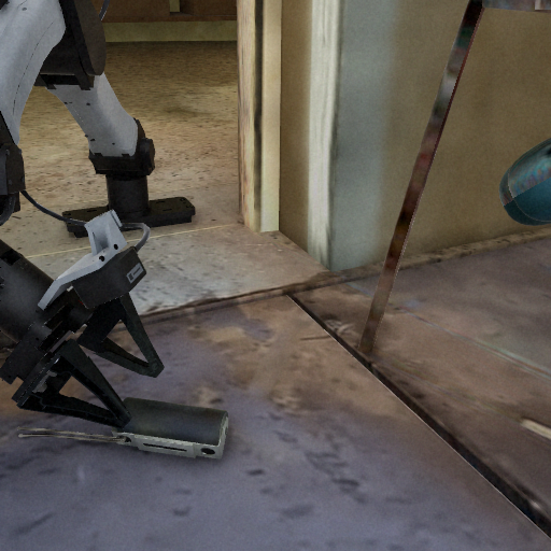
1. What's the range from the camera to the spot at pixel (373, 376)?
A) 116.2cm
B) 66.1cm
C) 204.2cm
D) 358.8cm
B) 66.1cm
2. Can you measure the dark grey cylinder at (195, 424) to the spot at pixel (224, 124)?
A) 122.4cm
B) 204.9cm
A) 122.4cm
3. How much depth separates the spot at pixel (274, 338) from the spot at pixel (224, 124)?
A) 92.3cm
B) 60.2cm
A) 92.3cm
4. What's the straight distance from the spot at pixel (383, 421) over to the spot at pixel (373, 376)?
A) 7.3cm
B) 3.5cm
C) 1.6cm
A) 7.3cm
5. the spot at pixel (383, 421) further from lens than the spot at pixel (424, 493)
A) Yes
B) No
A) Yes
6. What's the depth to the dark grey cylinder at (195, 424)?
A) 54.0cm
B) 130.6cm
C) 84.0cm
A) 54.0cm
